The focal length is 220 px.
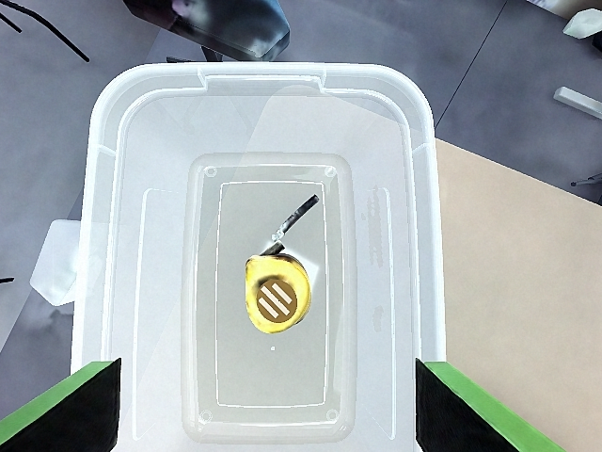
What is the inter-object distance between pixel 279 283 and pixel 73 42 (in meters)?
1.810

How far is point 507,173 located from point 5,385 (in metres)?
2.007

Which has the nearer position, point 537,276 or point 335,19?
point 537,276

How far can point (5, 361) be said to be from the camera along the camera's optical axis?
95.2 centimetres

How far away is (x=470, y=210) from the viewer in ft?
0.859

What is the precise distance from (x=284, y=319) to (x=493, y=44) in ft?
6.051

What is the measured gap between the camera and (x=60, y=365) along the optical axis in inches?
38.54

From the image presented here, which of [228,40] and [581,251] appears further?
[228,40]

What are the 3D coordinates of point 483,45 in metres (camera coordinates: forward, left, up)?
(1.289, -0.960, 0.970)

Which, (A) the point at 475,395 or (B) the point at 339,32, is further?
(B) the point at 339,32

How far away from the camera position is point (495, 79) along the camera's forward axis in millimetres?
1284

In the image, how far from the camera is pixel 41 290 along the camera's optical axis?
82.0 cm

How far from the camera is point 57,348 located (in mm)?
981

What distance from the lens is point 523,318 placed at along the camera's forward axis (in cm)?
26.1

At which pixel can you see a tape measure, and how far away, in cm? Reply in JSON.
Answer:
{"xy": [269, 313], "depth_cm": 18.4}

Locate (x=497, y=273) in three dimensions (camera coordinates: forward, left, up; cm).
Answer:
(26.1, -20.8, -5.2)

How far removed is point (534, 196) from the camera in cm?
27.0

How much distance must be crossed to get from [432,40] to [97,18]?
1805 mm
